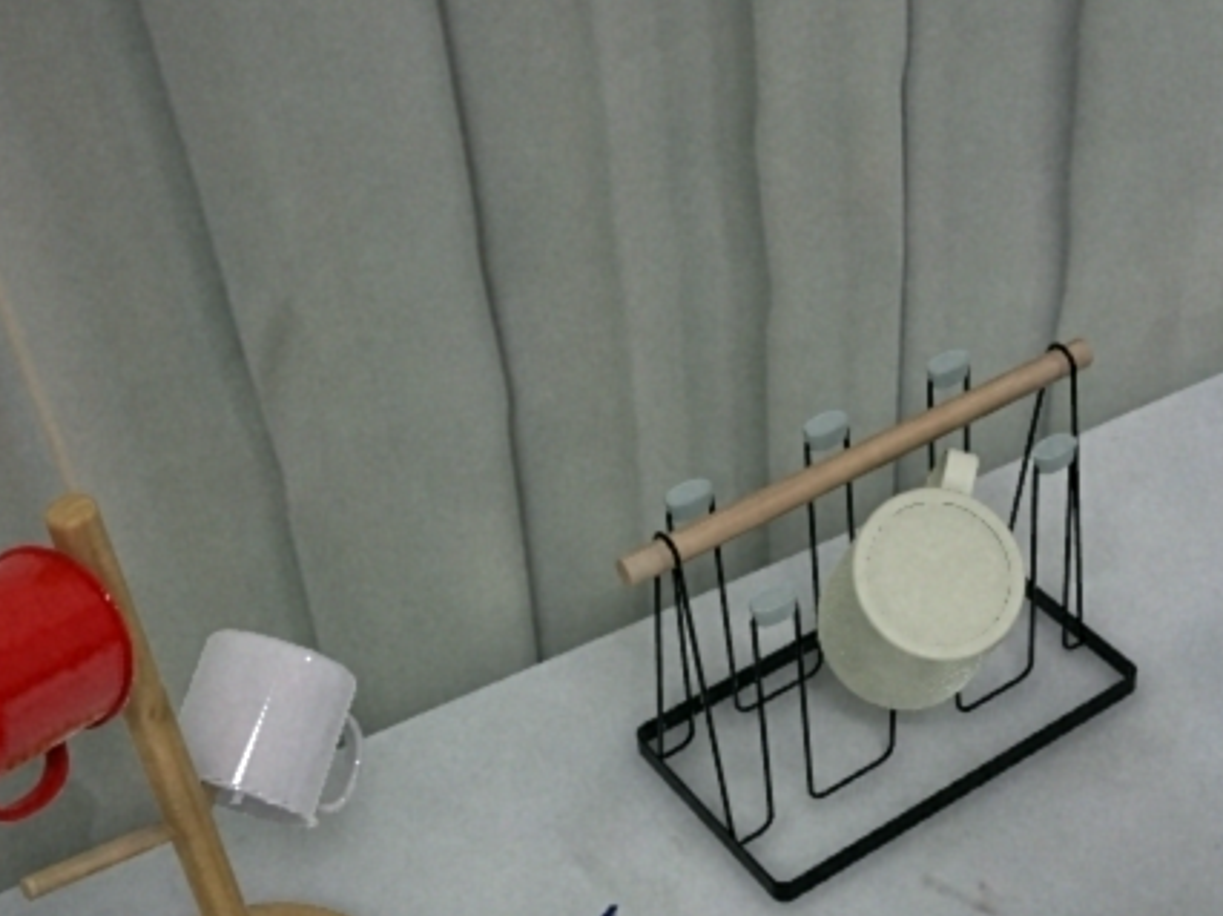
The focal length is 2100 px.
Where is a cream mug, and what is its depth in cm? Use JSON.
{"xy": [900, 595], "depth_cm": 94.5}
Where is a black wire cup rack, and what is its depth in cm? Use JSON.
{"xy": [785, 598], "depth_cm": 93.1}
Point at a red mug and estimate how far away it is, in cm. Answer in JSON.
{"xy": [1, 647], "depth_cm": 71.6}
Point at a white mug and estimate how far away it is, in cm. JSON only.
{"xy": [274, 696], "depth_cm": 88.2}
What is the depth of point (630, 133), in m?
0.97
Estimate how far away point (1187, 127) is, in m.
1.16
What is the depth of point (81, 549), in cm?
76.0
